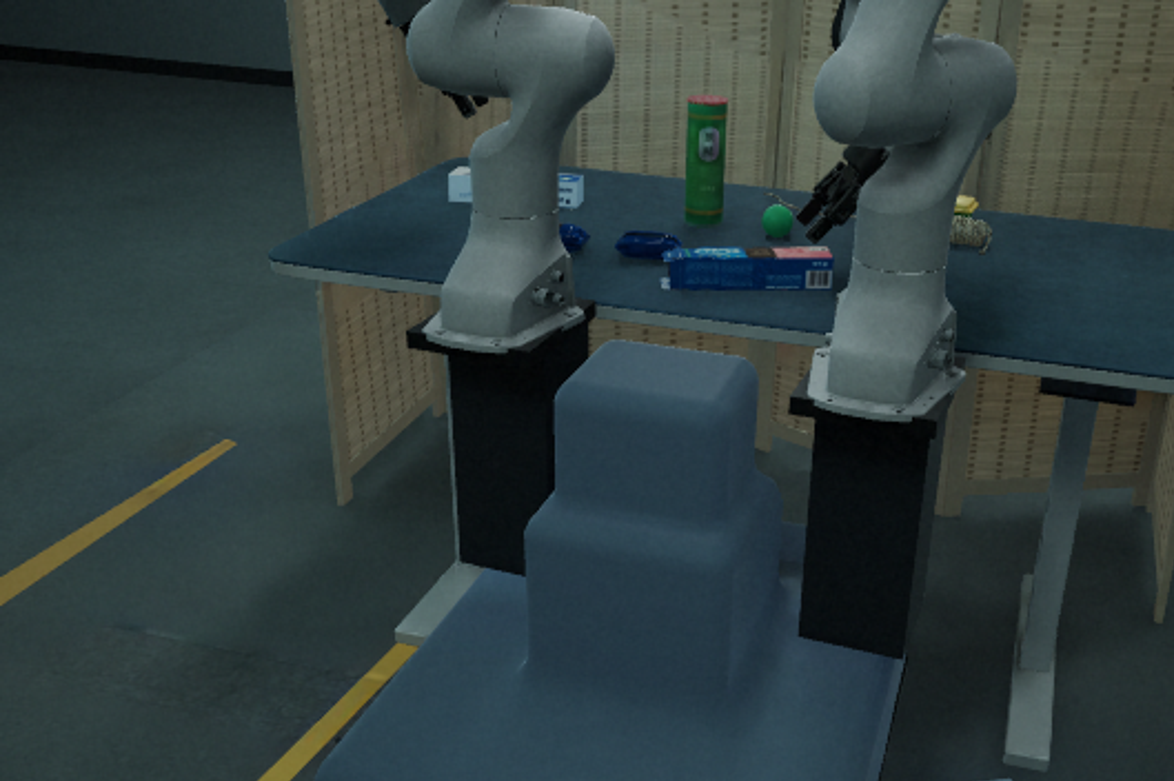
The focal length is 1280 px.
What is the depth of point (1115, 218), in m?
2.533
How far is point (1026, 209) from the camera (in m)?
2.492
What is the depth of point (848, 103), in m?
1.340
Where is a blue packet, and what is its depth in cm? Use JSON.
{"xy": [633, 245], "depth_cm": 194.7}
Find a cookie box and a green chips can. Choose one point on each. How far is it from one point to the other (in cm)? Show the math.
Cookie box: pixel (689, 269), depth ~ 183.4 cm
Green chips can: pixel (697, 138), depth ~ 207.0 cm
Offset in the image plane ~ 24.4 cm
Depth offset = 207.0 - 183.4 = 23.6 cm
Straight-line distance = sqrt(offset in the image plane**2 + depth offset**2) = sqrt(24.4**2 + 23.6**2) = 33.9 cm
